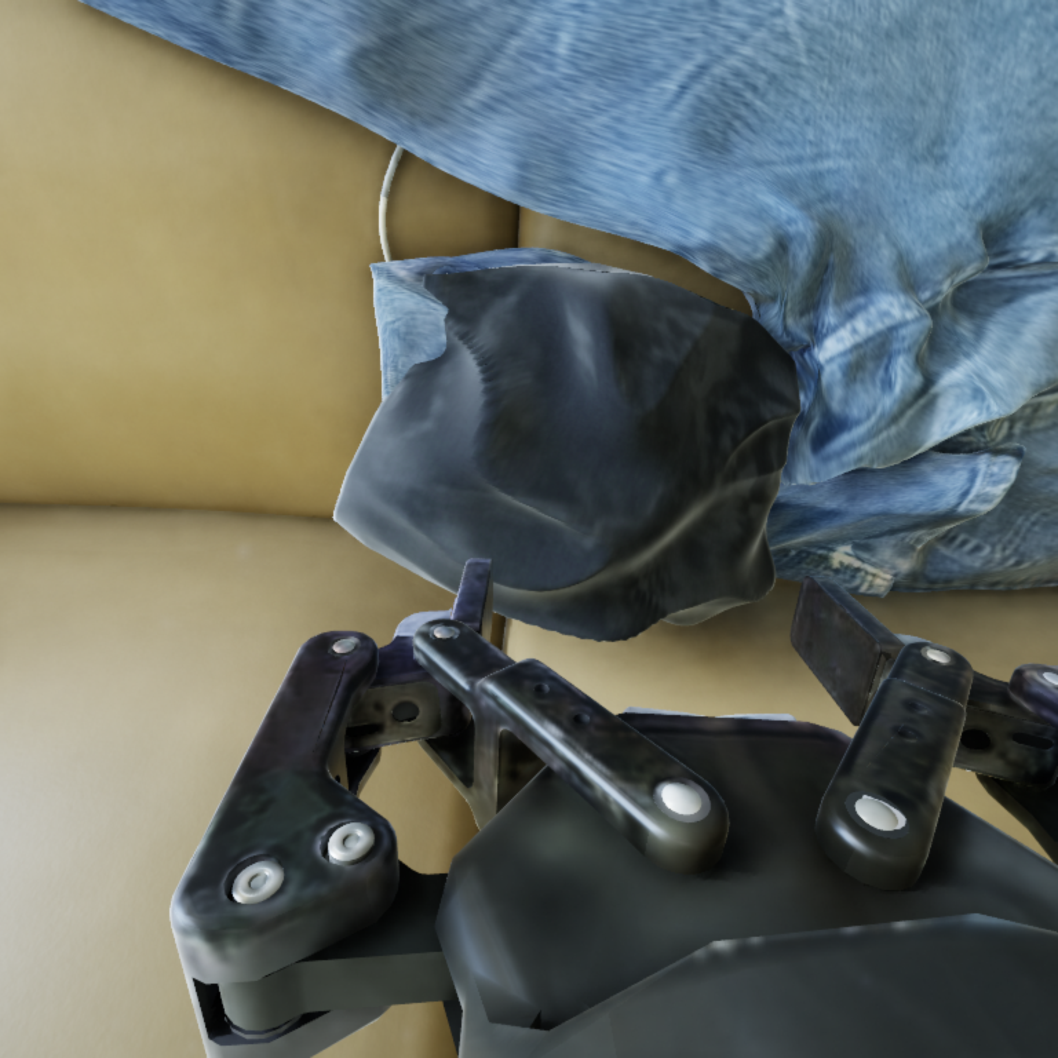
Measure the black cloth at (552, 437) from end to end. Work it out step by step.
True size ≈ 19.5 cm
Endpoints: (395, 385), (770, 510)
Size in the image = √((770 − 395)² + (510 − 385)²) = 395 px
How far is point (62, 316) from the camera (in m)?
0.310
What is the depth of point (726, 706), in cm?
29.8
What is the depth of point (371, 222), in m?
0.288
